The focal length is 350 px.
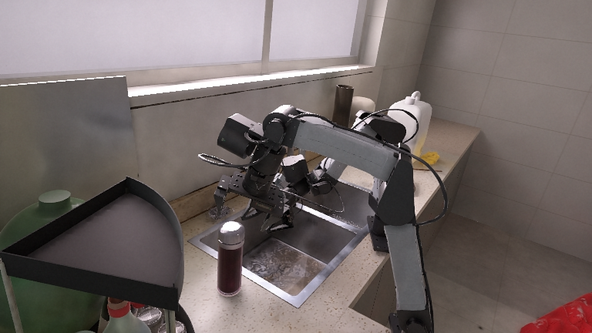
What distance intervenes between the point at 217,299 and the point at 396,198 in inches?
20.66

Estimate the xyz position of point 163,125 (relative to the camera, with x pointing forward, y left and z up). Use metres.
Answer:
(0.980, 0.373, 0.116)

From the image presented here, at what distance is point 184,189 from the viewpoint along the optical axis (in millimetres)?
1124

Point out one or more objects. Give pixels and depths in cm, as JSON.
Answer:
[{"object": "black corner rack", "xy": [119, 254], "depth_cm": 54.7}]

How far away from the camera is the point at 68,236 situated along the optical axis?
1.885 feet

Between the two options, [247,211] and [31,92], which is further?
[247,211]

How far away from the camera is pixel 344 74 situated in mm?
1801

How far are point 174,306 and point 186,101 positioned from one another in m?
0.690

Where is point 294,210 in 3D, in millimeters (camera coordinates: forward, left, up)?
(1321, 7, -165)

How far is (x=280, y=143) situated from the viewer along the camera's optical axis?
2.070ft

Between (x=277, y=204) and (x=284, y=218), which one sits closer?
(x=277, y=204)

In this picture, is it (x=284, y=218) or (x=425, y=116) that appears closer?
(x=284, y=218)

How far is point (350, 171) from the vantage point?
1680mm

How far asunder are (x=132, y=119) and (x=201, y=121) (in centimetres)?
23.4

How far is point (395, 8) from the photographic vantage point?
6.794ft

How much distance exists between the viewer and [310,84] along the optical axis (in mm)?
1553

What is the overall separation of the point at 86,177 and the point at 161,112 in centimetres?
25.6

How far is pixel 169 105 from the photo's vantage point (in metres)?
0.977
